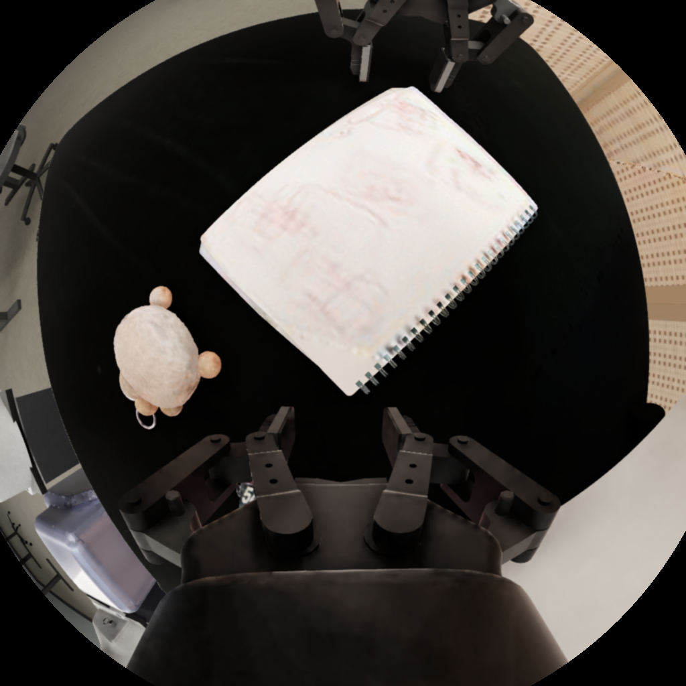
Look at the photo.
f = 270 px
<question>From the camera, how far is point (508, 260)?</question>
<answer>The estimated depth of point (508, 260) from the camera is 16.9cm.</answer>
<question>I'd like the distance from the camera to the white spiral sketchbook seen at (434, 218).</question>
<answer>The estimated depth of the white spiral sketchbook seen at (434, 218) from the camera is 15.7cm.</answer>
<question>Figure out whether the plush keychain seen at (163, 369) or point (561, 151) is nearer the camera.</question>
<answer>Between the plush keychain seen at (163, 369) and point (561, 151), the nearer to the camera turns out to be the plush keychain seen at (163, 369).</answer>
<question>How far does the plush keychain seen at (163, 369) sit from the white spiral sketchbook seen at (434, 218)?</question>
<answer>The distance separating the white spiral sketchbook seen at (434, 218) and the plush keychain seen at (163, 369) is roughly 18.9cm.</answer>
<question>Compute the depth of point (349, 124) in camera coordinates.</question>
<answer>The z-distance from the camera to point (349, 124) is 15.0cm.</answer>
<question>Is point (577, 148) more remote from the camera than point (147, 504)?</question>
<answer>yep</answer>
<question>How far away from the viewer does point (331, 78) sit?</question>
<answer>Point (331, 78) sits 15.2cm from the camera.</answer>
